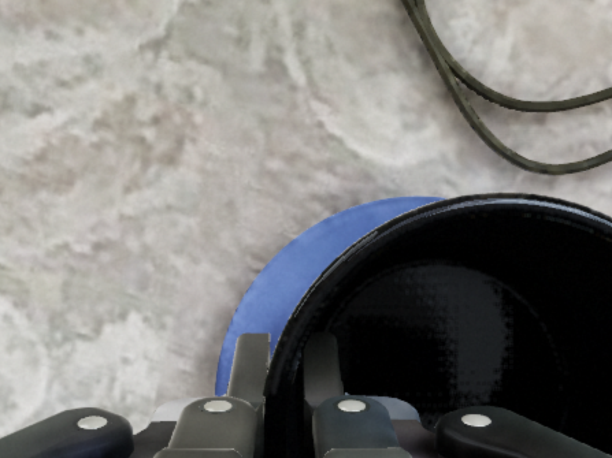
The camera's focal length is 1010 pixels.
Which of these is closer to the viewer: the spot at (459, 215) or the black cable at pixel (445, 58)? Closer: the spot at (459, 215)
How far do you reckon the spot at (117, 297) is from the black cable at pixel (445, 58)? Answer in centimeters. Approximately 11.7 cm.
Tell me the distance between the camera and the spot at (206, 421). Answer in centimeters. About 14.9 cm.
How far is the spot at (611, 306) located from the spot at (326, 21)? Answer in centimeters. roughly 13.1 cm
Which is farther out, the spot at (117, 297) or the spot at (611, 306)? Probably the spot at (117, 297).
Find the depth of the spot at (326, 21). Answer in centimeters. The camera is 29.7 cm from the spot at (326, 21).
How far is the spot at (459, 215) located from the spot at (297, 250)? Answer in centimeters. Estimated: 10.5 cm.
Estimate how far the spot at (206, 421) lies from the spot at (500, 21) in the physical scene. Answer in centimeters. About 18.8 cm.
